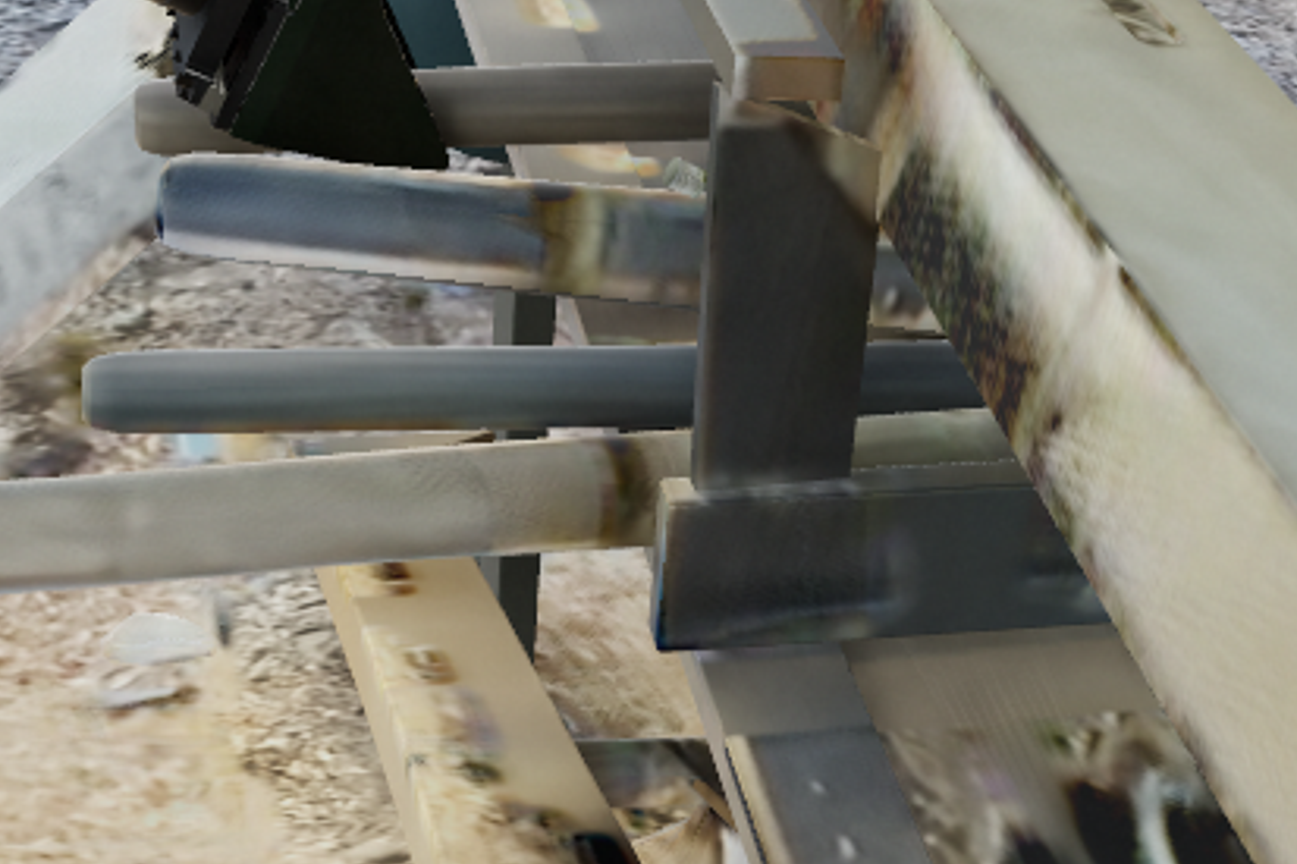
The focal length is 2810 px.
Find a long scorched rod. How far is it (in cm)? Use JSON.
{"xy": [441, 491], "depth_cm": 78.4}
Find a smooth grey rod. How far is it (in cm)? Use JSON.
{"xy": [356, 400], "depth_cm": 84.2}
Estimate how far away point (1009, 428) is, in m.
0.632
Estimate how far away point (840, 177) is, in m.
0.725
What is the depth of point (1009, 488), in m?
0.765
